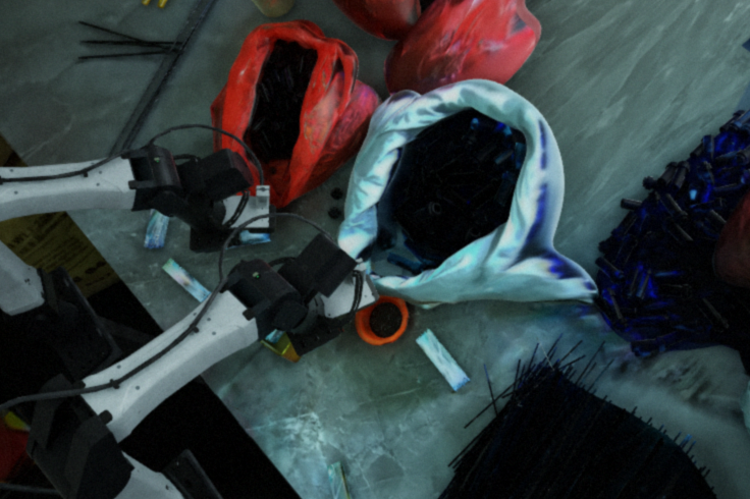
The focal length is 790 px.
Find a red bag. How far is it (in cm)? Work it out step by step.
Location: (471, 14)
Endpoints: (387, 89), (525, 6)
Span in pixels = √((525 - 387)² + (89 - 6)²) = 161 px
Real span ≈ 27.7 cm
Distance = focal length × real span / span in pixels = 790 × 27.7 / 161 = 135.9 cm
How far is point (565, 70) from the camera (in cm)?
136.1
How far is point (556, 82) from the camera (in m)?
1.354
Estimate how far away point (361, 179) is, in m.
1.201
